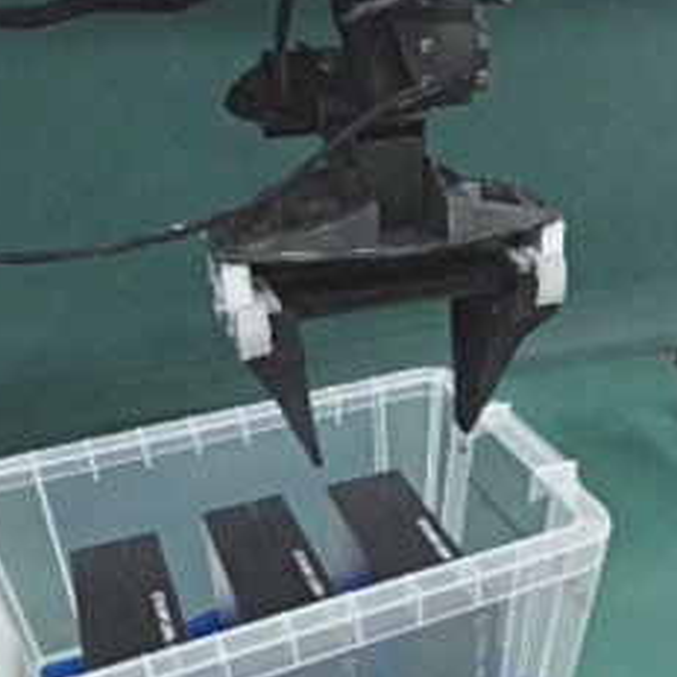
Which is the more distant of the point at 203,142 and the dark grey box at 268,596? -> My answer is the point at 203,142.
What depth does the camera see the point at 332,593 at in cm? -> Around 40.2 cm.
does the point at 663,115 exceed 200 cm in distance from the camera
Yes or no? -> No
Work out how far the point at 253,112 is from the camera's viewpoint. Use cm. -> Roughly 42.0 cm.
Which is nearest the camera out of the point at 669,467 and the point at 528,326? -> The point at 528,326 is closer.
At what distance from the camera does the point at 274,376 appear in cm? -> Roughly 34.4 cm from the viewpoint.
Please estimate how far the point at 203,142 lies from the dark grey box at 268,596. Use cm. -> 39.4 cm
